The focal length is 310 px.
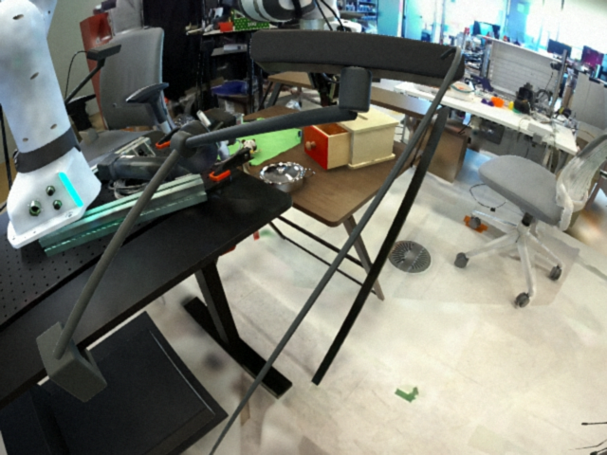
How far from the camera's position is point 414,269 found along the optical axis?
1447mm

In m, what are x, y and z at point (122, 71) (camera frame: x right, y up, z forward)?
(-0.975, 0.842, 1.348)

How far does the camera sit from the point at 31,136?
1.160 feet

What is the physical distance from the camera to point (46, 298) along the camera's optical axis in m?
0.385

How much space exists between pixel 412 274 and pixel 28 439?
166.1cm

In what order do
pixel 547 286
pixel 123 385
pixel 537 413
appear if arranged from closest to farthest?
pixel 123 385 < pixel 537 413 < pixel 547 286

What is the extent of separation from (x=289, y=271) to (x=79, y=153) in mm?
1113

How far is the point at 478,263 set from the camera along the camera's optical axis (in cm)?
145.7

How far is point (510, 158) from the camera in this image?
1.371 meters

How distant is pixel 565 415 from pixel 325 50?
59.41 inches

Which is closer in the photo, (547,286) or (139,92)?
(139,92)

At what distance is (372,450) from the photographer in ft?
2.758

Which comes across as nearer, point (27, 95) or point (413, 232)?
point (27, 95)

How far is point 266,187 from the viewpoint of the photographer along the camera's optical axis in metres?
0.605

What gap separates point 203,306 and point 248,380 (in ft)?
1.278

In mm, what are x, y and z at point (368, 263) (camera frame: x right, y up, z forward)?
(191, -107, 904)

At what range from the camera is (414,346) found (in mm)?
1140
